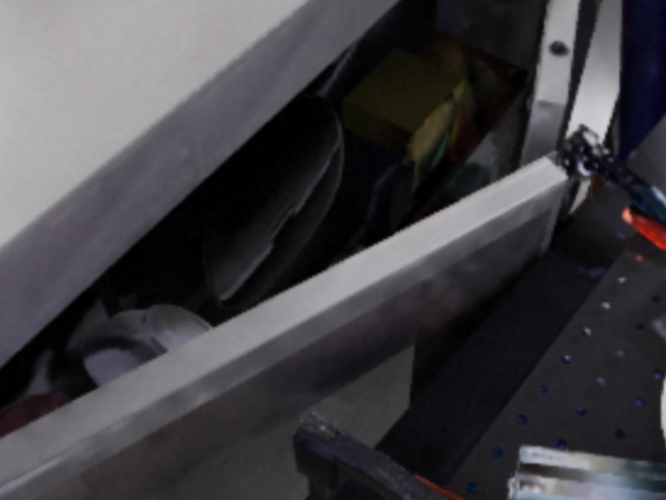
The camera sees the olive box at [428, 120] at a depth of 86.3 centimeters.
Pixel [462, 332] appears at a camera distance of 55.9 centimeters.
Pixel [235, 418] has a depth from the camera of 45.7 centimeters.
